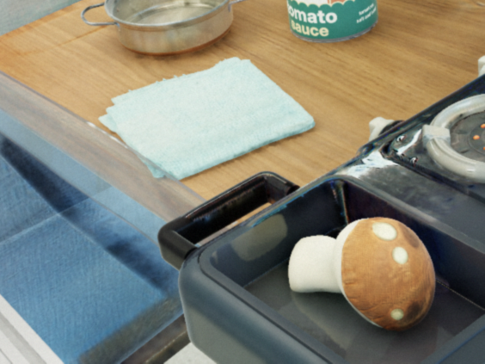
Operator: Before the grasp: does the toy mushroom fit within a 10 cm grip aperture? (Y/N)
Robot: Y
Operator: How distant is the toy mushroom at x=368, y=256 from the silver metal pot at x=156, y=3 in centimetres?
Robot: 43.7 cm
